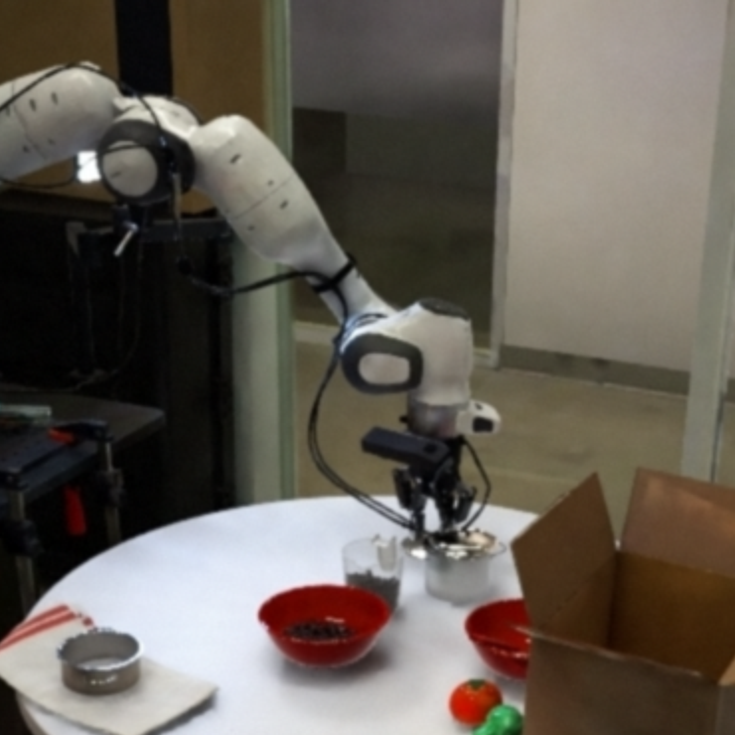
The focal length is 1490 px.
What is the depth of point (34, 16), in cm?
314.5
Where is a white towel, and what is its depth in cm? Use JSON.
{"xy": [169, 700], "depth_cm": 171.9}
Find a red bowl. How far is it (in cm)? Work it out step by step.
Position in the image: (340, 652)
Endpoints: (262, 626), (383, 626)
Span in the image = 383 - 262 = 121 px
Physical span ~ 14.6 cm
Distance from the camera = focal length * physical span / span in the image = 1490 * 14.6 / 121 = 179.8 cm
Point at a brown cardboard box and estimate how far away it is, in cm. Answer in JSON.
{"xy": [652, 712], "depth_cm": 154.2}
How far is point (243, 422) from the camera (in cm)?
376.0
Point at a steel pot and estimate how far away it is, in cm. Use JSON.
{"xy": [443, 569], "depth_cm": 200.0}
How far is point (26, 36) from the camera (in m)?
3.17
